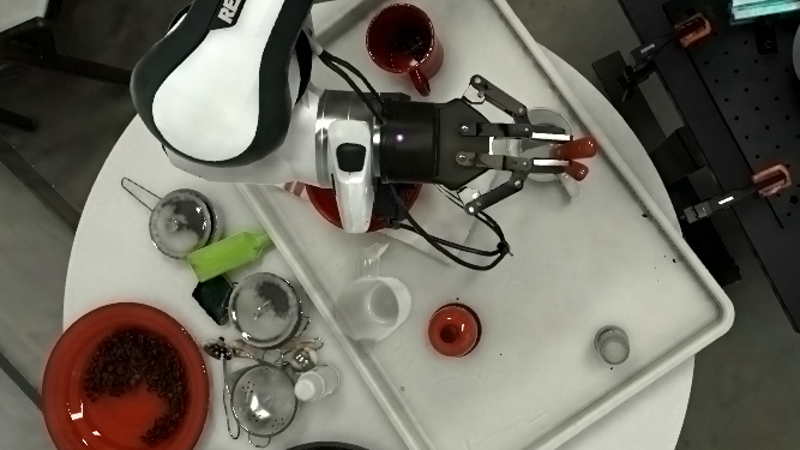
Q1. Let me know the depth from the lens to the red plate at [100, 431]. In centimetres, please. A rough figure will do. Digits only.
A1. 88

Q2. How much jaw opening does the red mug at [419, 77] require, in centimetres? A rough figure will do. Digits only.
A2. 11

